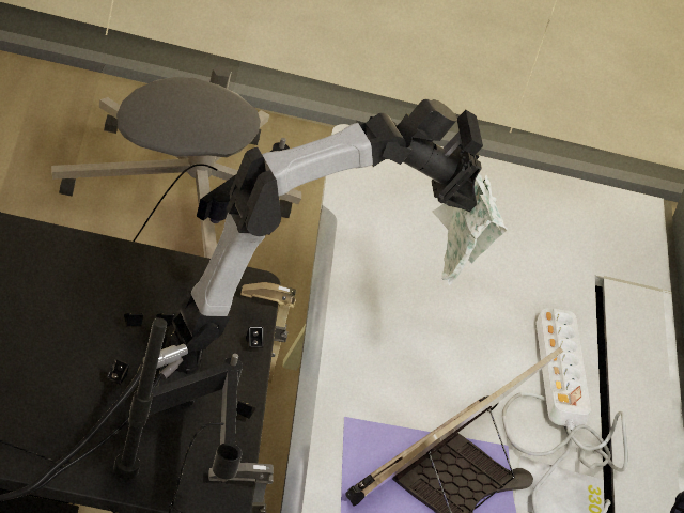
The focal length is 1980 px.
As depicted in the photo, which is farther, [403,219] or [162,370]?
[403,219]

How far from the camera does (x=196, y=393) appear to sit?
335.9 cm

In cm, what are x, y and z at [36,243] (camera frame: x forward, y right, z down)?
(381.2, -58.8, -2.6)

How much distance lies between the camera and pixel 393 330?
12.728ft

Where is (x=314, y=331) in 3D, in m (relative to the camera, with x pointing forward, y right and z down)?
(3.830, -0.053, 0.146)

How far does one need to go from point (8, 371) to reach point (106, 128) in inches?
74.11

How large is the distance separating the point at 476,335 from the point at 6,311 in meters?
0.929

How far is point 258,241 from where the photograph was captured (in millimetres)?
3442

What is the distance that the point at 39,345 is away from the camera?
3.594 meters

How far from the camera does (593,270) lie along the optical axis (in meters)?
4.175

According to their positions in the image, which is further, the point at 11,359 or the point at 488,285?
the point at 488,285

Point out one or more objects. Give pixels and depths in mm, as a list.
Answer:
- white cloth [479,234]: 3539 mm
- white power cable [591,448]: 3719 mm
- brown wooden board [457,483]: 3588 mm

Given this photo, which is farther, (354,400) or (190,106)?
(190,106)

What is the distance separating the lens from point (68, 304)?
12.137ft

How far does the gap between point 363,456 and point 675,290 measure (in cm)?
94.9

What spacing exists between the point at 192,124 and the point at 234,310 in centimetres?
99.7

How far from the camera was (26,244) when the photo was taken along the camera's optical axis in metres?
3.803

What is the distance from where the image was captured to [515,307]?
402.2 cm
